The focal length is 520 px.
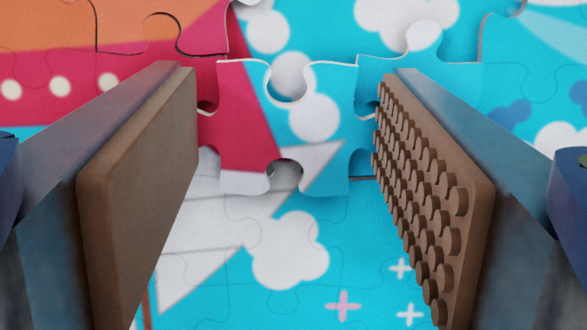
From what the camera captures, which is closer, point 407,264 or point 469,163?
point 469,163

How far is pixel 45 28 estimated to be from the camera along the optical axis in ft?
0.350

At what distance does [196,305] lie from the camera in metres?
0.127

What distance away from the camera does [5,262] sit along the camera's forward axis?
3.9cm

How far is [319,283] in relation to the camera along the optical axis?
0.413ft

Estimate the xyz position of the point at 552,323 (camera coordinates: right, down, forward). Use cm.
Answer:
(2.1, 1.3, 4.2)

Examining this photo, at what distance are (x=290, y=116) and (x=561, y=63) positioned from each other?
0.061m

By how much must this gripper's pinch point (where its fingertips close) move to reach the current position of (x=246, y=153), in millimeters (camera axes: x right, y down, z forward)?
(-8, 7, 2)

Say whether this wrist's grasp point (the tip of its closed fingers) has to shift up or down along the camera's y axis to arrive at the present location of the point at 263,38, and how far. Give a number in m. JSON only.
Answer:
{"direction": "up", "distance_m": 0.018}

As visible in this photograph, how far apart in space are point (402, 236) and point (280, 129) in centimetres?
3.7

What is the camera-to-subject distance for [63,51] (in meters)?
0.108

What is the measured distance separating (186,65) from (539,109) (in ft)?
0.255

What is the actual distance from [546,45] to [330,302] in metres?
0.076

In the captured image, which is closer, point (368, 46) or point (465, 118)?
point (465, 118)

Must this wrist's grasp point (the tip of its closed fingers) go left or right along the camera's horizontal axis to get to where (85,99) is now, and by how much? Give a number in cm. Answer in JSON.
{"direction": "left", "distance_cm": 4.3}

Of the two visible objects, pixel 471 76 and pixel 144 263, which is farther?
pixel 471 76

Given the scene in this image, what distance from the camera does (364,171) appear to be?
11.7cm

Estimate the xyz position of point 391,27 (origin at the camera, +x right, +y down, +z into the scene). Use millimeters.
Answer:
(21, -30, 111)

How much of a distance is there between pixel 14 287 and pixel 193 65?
76 millimetres

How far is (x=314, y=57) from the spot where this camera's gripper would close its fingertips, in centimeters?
1.8

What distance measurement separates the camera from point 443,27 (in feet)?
0.364

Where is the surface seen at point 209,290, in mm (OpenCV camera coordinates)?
(-21, 31, 126)

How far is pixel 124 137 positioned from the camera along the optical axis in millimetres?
60

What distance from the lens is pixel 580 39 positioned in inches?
4.34
